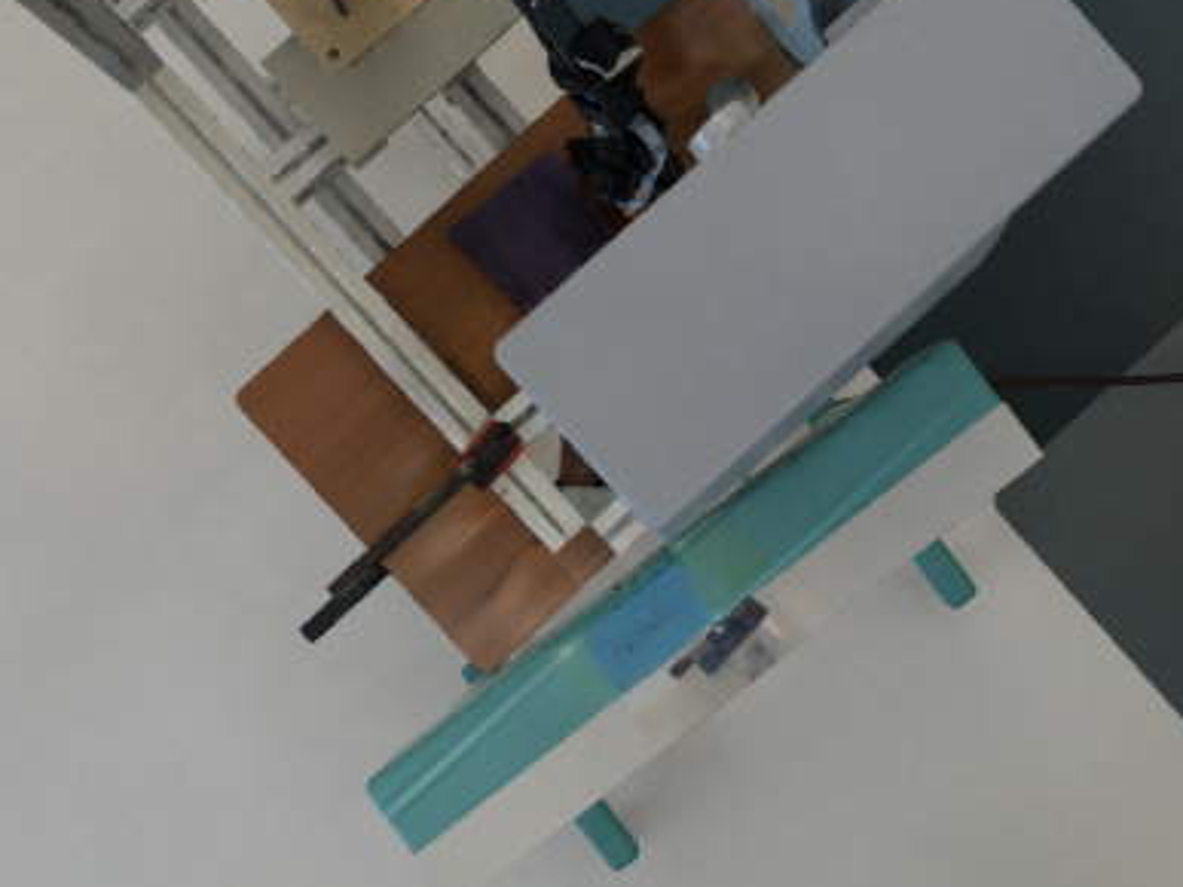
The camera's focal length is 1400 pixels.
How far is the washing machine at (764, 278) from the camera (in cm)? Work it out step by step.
Real size: about 36.4 cm
Endpoints: (576, 449), (1070, 3)
Apparent size = sqrt((1070 - 576)^2 + (449 - 3)^2) = 666 px
Distance = focal length * real size / apparent size = 1400 * 36.4 / 666 = 76.5 cm
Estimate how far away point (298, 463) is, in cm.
121.0
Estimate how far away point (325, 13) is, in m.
1.124
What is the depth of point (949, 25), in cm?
76.2
